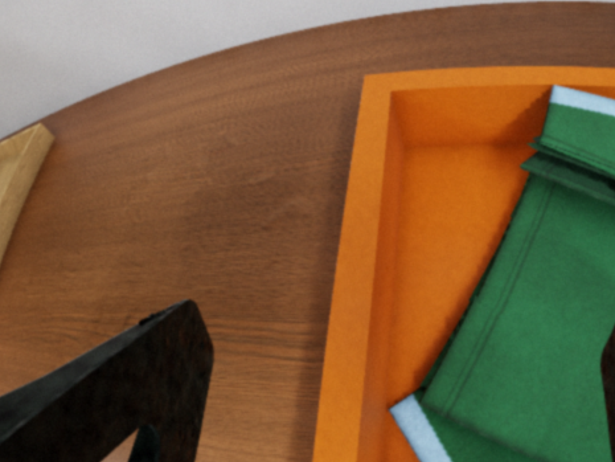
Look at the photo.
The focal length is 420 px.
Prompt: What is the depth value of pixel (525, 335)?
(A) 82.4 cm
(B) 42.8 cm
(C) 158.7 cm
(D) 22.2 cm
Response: D

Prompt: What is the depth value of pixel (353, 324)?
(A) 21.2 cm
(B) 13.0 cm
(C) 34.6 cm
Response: A

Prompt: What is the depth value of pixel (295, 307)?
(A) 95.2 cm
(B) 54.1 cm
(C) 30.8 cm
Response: C

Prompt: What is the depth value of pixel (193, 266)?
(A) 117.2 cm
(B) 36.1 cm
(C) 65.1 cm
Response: B

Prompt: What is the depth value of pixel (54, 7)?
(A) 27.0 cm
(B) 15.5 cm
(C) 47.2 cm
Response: C

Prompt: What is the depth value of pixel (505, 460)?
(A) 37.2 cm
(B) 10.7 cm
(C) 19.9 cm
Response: C

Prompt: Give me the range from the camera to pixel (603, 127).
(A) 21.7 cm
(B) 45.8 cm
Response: A

